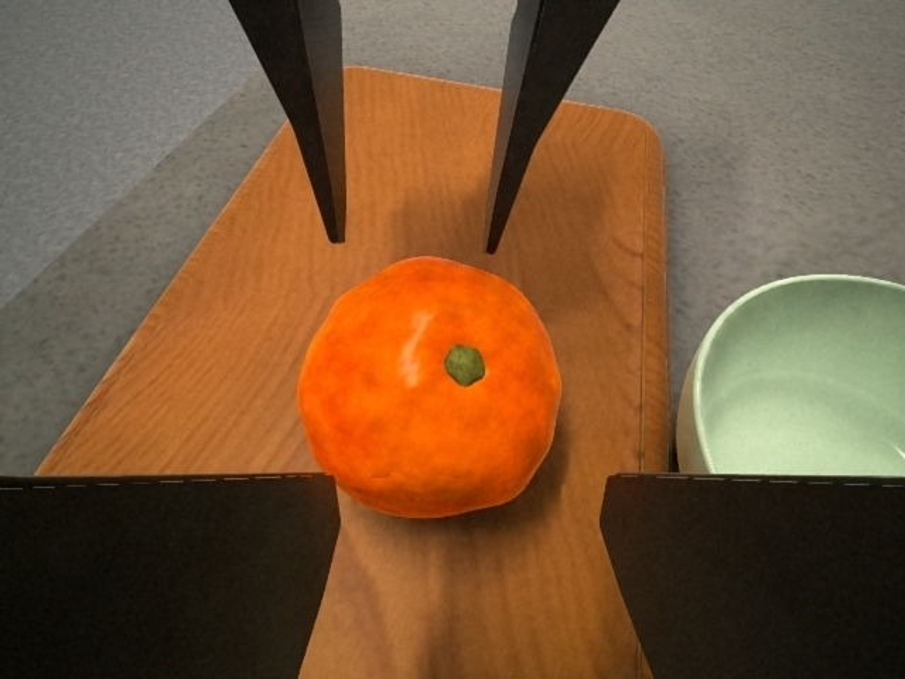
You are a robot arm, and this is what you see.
Before I pick it up, is the orange wider than 3.1 centimetres?

yes

What depth would a depth sensor at the camera report for the orange?

about 11.4 centimetres

